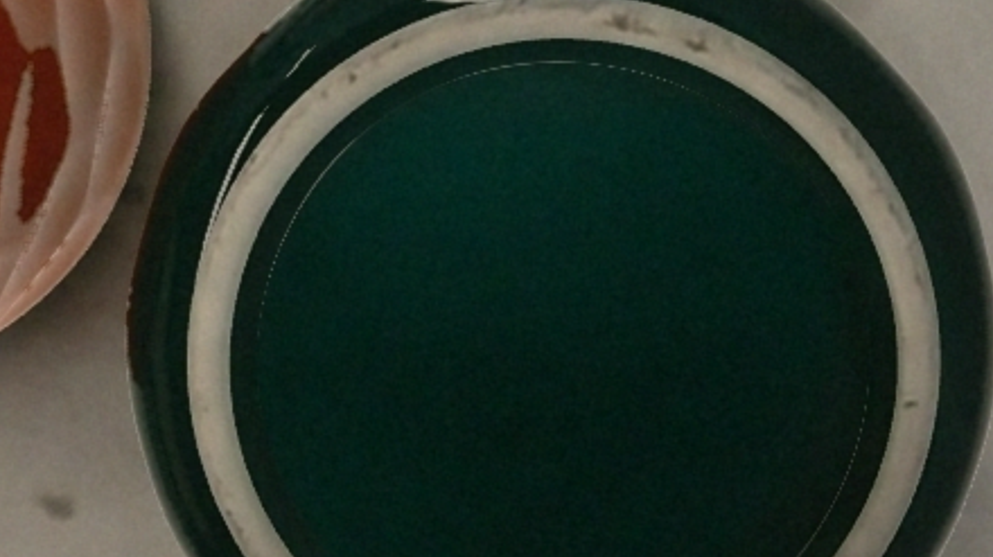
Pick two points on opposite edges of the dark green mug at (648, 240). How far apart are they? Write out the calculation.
Physical size ≈ 8.0 cm
Opposite edges: (131, 410), (952, 142)
Apparent size = √((952 − 131)² + (410 − 142)²) = 864 px
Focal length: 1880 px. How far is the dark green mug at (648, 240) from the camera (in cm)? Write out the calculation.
Depth = focal length × physical size ÷ apparent size = 1880 × 8.0 ÷ 864 = 17.4 cm
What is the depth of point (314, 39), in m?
0.169
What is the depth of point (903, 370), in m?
0.173
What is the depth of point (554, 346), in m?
0.174
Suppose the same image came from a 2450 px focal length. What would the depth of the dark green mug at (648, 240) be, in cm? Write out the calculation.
Depth = focal length × physical size ÷ apparent size = 2450 × 8.0 ÷ 864 = 22.7 cm
